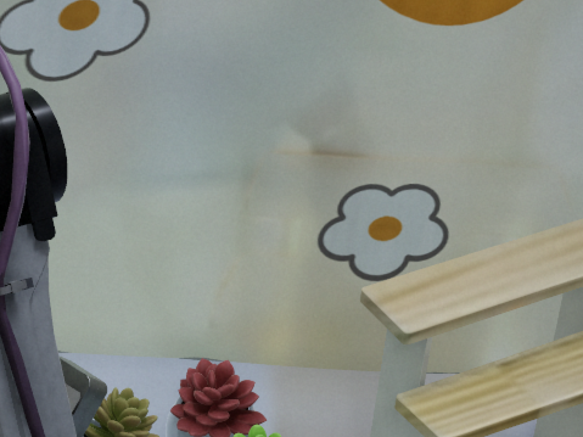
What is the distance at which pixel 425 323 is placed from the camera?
1.483 meters

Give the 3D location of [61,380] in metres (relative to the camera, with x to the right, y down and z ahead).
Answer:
(-0.119, 0.084, 1.238)

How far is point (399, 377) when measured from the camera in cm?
153.2

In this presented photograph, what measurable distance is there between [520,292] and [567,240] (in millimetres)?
72

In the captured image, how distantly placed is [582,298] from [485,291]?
0.357 ft

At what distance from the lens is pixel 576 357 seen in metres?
1.552

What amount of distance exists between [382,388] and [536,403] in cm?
10.4

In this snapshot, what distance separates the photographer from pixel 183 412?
1607mm

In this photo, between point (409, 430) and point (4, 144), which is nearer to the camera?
point (4, 144)

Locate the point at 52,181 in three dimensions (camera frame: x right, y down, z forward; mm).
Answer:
(-123, -19, 1231)

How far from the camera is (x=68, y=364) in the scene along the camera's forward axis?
1.486 m

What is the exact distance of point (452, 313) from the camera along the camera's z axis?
1.494 meters

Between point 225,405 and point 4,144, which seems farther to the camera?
point 225,405

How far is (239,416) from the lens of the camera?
1.608m

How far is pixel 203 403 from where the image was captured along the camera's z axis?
62.87 inches

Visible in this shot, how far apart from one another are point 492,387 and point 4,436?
403 millimetres

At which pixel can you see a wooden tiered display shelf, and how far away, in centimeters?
(582, 363), 154.7 centimeters
